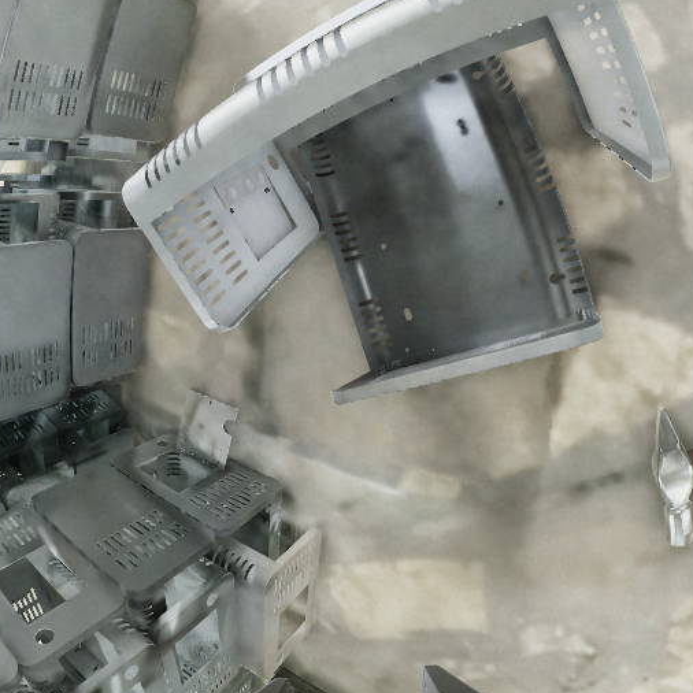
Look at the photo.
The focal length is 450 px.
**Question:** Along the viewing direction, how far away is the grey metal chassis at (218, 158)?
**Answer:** 19.7 centimeters

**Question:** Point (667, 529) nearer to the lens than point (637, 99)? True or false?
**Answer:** false

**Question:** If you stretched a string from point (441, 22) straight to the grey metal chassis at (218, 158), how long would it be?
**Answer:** 11.6 centimeters

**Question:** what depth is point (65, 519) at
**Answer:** 35.6 centimeters

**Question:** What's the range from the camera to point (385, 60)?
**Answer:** 15.2 centimeters

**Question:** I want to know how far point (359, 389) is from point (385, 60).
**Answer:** 20.0 centimeters

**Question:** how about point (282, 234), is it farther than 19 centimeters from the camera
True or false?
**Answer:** true

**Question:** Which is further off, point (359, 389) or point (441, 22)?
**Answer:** point (359, 389)

